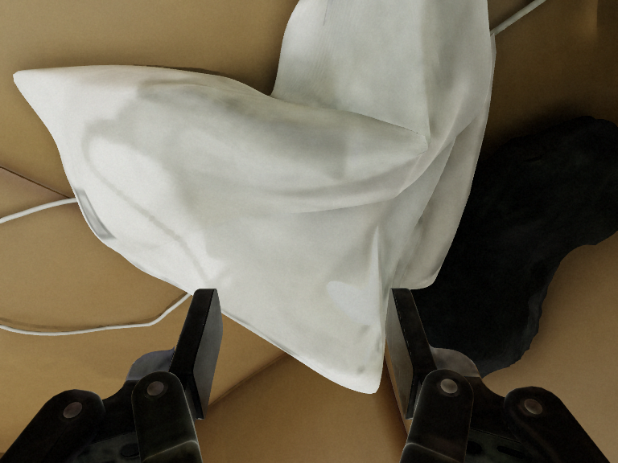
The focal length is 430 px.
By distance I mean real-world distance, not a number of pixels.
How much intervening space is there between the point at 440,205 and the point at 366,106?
12.1cm

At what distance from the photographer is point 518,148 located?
1.001ft

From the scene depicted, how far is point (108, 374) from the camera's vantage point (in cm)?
57.7

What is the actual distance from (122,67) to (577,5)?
25.3 centimetres

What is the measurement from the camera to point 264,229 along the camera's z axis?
24.2 cm

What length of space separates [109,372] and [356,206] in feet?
1.687

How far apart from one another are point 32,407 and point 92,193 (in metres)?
0.502

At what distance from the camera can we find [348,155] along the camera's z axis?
140 millimetres

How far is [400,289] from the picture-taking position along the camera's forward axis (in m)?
0.144

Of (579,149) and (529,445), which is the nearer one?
(529,445)

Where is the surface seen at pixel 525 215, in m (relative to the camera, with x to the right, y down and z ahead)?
(0.147, -0.011, 0.291)

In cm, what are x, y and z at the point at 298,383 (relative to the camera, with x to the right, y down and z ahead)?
(-1.4, 19.7, 55.6)

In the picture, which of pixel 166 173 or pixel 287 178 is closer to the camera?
pixel 287 178

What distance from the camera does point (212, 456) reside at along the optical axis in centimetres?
63.8

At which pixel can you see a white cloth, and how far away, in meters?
(309, 202), 0.185 meters

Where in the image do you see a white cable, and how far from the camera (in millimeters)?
[184, 298], 421 millimeters

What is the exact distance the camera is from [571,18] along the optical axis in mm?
251

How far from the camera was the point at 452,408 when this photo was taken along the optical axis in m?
0.101

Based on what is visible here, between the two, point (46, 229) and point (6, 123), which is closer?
point (6, 123)
